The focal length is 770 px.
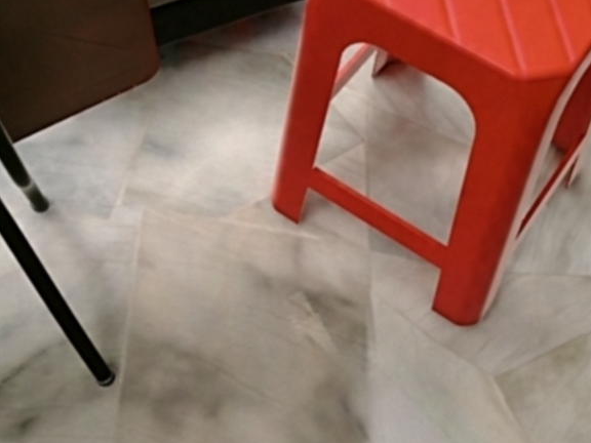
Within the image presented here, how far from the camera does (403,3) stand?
2.418 ft

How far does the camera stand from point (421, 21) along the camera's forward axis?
2.385 ft

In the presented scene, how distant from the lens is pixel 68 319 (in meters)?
0.92

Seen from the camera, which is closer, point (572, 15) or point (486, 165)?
point (572, 15)

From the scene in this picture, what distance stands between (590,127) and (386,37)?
0.41 meters

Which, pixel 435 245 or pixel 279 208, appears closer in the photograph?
pixel 435 245

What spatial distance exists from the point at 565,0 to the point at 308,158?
375 millimetres

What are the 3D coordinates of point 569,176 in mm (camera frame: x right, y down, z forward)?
(407, -66, 1129)

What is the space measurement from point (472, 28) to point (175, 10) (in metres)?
0.58

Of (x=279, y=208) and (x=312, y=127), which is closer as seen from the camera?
(x=312, y=127)

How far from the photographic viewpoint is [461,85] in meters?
0.75

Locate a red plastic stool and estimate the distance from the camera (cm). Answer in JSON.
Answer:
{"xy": [549, 21], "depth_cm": 72.8}

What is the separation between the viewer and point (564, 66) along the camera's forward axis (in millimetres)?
701

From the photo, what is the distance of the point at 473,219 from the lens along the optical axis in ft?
2.87

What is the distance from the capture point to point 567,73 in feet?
2.30

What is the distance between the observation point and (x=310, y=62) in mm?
865

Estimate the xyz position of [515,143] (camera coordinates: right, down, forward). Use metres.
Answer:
(0.217, -0.077, 0.755)

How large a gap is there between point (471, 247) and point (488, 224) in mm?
57
